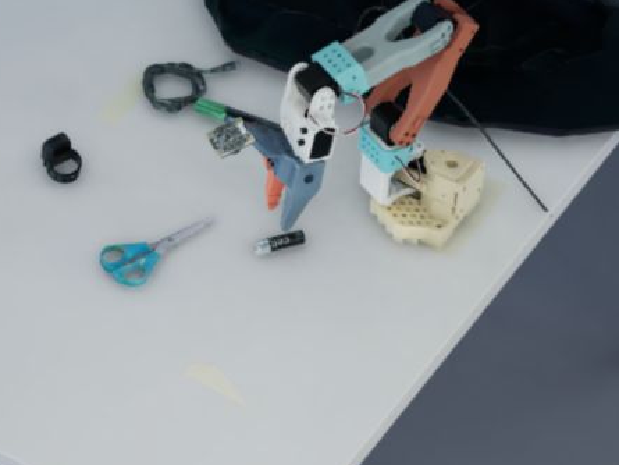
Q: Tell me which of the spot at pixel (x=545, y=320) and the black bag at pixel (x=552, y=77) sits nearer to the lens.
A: the black bag at pixel (x=552, y=77)
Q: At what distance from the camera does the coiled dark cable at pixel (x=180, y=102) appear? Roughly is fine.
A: 270 centimeters
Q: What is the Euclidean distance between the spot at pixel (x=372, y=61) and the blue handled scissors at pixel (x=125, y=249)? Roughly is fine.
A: 32 centimeters
